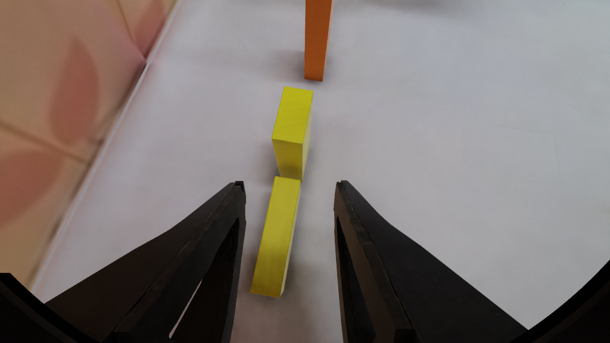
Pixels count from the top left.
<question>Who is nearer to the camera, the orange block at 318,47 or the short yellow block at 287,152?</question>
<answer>The short yellow block is closest.</answer>
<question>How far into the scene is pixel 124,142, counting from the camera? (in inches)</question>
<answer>Looks like 7.1 in.</answer>
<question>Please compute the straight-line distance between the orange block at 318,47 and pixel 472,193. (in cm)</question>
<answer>Around 13.9 cm.</answer>
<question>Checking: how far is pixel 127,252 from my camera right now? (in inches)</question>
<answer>About 6.1 in.</answer>
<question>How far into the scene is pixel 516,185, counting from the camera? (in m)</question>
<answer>It's about 0.173 m away.</answer>
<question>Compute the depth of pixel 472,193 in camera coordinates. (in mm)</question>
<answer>About 171 mm from the camera.</answer>
